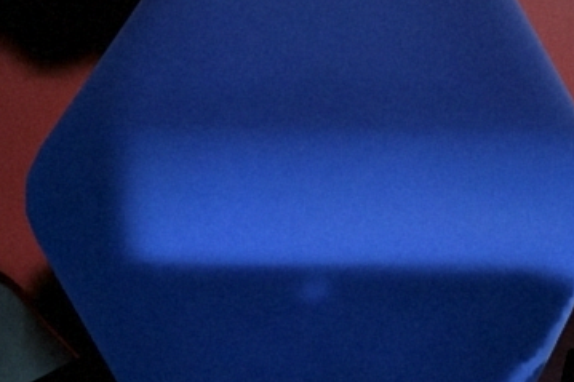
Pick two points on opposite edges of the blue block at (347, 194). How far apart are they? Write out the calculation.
Real span: about 7.3 cm
Endpoints: (91, 338), (559, 76)
Span in pixels = sqrt((559 - 91)^2 + (338 - 76)^2) = 536 px
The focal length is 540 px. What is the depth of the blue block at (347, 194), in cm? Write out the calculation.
Distance = focal length * real span / span in pixels = 540 * 7.3 / 536 = 7.4 cm
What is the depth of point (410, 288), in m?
0.07
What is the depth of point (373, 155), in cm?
6.1
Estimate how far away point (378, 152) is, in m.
0.06
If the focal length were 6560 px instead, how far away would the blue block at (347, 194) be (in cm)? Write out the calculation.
Distance = focal length * real span / span in pixels = 6560 * 7.3 / 536 = 89.3 cm
